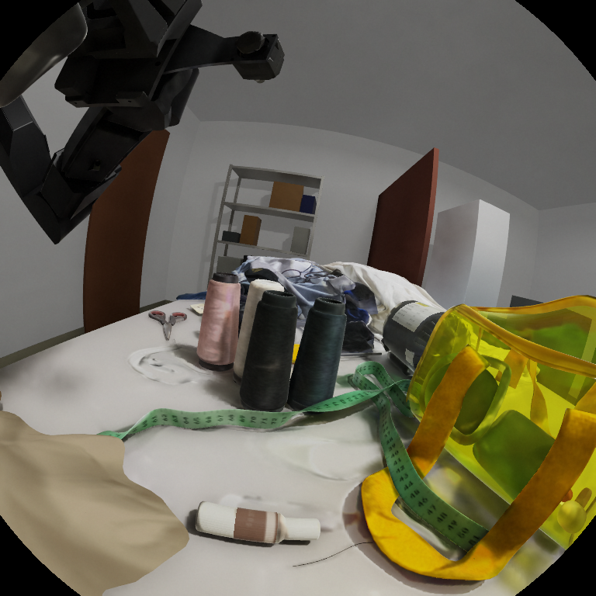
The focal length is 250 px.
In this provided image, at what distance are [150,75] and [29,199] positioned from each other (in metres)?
0.368

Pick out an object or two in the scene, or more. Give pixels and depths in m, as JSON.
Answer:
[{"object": "green tape measure", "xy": [459, 531], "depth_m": 0.090}, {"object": "dark cloth", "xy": [359, 293], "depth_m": 0.576}, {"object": "clear yellow bag", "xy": [500, 375], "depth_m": 0.154}, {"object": "black thread cone", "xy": [262, 372], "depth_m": 0.224}, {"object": "pink thread cone", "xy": [210, 346], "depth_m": 0.291}, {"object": "dark teal thread cone", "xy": [323, 316], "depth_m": 0.237}]

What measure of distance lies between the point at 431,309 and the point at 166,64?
1.478ft

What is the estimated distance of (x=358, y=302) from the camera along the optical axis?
1.894 ft

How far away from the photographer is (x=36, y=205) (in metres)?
0.229

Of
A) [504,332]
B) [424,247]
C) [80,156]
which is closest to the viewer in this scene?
[504,332]

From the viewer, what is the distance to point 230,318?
0.295 meters

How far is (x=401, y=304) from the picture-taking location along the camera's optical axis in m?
0.452

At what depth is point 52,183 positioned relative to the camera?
20.5cm

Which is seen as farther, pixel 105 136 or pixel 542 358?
pixel 105 136

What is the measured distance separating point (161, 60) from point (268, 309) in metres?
0.212

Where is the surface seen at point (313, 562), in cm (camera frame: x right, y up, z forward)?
(0.9, -14.6, 8.5)

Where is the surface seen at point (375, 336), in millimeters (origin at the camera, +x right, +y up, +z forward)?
(173, -85, 542)

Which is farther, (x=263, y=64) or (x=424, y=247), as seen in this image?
(x=424, y=247)

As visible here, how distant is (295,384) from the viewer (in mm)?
252

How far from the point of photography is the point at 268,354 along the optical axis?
22.2 centimetres

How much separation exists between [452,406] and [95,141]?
43.6 cm

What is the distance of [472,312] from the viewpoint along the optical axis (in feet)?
0.688
